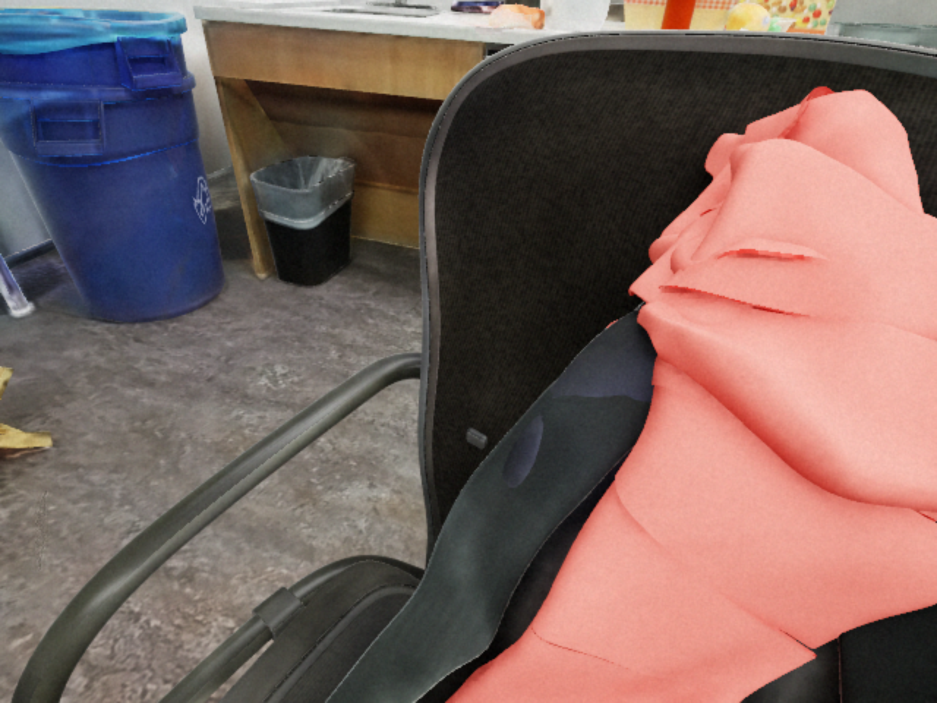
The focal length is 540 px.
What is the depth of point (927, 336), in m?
0.234
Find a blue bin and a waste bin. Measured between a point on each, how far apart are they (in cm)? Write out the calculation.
Blue bin: at (117, 194), depth: about 150.3 cm
Waste bin: at (286, 199), depth: about 177.7 cm
Gap across the image: about 38.2 cm
Depth gap = 177.7 - 150.3 = 27.4 cm
Total distance = sqrt(gap across the image^2 + depth gap^2) = sqrt(38.2^2 + 27.4^2) = 47.0 cm
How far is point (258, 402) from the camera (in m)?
1.469
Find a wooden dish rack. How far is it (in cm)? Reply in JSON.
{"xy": [35, 438], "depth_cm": 126.2}
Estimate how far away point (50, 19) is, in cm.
125.9
